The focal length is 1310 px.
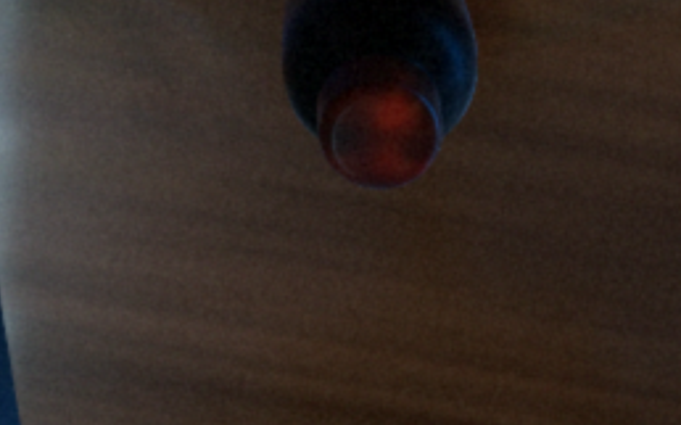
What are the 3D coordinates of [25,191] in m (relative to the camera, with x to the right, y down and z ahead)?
(-0.041, -0.003, 0.169)

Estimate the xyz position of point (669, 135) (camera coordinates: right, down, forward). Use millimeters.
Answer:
(41, -10, 165)

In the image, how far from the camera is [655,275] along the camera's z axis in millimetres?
176

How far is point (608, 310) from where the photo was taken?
0.178m

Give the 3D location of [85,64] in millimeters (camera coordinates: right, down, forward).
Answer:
(-31, -18, 160)

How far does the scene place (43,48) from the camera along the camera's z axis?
0.159m

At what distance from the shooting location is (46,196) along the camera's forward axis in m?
0.169

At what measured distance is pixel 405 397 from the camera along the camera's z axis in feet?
0.610

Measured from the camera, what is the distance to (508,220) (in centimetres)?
17.1

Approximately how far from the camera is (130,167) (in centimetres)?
16.7

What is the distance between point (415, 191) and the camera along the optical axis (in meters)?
0.169

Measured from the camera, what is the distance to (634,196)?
0.169 m
